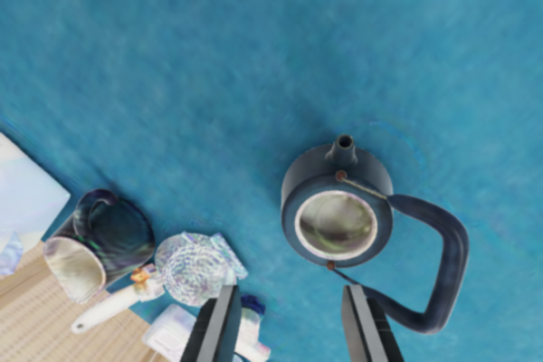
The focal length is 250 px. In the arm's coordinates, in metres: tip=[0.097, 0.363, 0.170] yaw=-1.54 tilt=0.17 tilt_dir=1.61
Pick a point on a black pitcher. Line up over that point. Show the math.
Black pitcher: pixel (128, 242)
Where the gripper would land: (314, 187)
Gap right in the picture ≈ -0.182 m
Gap up in the picture ≈ -0.061 m
Picture right, in the arm's axes = (cos(yaw), sin(yaw)) = (cos(-1.54), sin(-1.54)) = (0.031, -1.000)
Picture up, in the arm's axes = (-sin(yaw), cos(yaw)) = (1.000, 0.031)
Move = gap right × picture right + gap up × picture up = -0.182 × (0.031, -1.000) + (-0.061) × (1.000, 0.031) = (-0.067, 0.180) m
New position = tip + move = (0.097, 0.363) + (-0.067, 0.180) = (0.030, 0.543) m
Distance to move = √((-0.067)² + 0.180²) = 0.192 m
Lined up before the move (within 0.02 m)? 0.192 ≥ 0.02, so no
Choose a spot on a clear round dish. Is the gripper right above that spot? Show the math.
Clear round dish: pixel (185, 259)
Where the gripper would land: (314, 187)
Gap right in the picture ≈ -0.127 m
Gap up in the picture ≈ -0.080 m
Picture right, in the arm's axes = (cos(yaw), sin(yaw)) = (cos(-1.54), sin(-1.54)) = (0.031, -1.000)
Picture up, in the arm's axes = (-sin(yaw), cos(yaw)) = (1.000, 0.031)
Move = gap right × picture right + gap up × picture up = -0.127 × (0.031, -1.000) + (-0.080) × (1.000, 0.031) = (-0.084, 0.125) m
New position = tip + move = (0.097, 0.363) + (-0.084, 0.125) = (0.013, 0.488) m
Distance to move = √((-0.084)² + 0.125²) = 0.151 m
Lined up (within 0.02 m)? 0.151 ≥ 0.02, so no
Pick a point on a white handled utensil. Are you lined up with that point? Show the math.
White handled utensil: pixel (153, 285)
Where the gripper would land: (314, 187)
Gap right in the picture ≈ -0.171 m
Gap up in the picture ≈ -0.120 m
Picture right, in the arm's axes = (cos(yaw), sin(yaw)) = (cos(-1.54), sin(-1.54)) = (0.031, -1.000)
Picture up, in the arm's axes = (-sin(yaw), cos(yaw)) = (1.000, 0.031)
Move = gap right × picture right + gap up × picture up = -0.171 × (0.031, -1.000) + (-0.120) × (1.000, 0.031) = (-0.125, 0.167) m
New position = tip + move = (0.097, 0.363) + (-0.125, 0.167) = (-0.028, 0.530) m
Distance to move = √((-0.125)² + 0.167²) = 0.209 m
Lined up (within 0.02 m)? 0.209 ≥ 0.02, so no
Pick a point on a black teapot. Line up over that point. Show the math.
Black teapot: pixel (352, 195)
Where the gripper would land: (314, 187)
Gap right in the picture ≈ 0.030 m
Gap up in the picture ≈ 0.019 m, ignoring height (the point only appears below the landing spot because of the viewpoint)
Picture right, in the arm's axes = (cos(yaw), sin(yaw)) = (cos(-1.54), sin(-1.54)) = (0.031, -1.000)
Picture up, in the arm's axes = (-sin(yaw), cos(yaw)) = (1.000, 0.031)
Move = gap right × picture right + gap up × picture up = 0.030 × (0.031, -1.000) + 0.019 × (1.000, 0.031) = (0.020, -0.029) m
New position = tip + move = (0.097, 0.363) + (0.020, -0.029) = (0.117, 0.334) m
Distance to move = √(0.020² + (-0.029)²) = 0.035 m
Lined up before the move (within 0.02 m)? 0.035 ≥ 0.02, so no
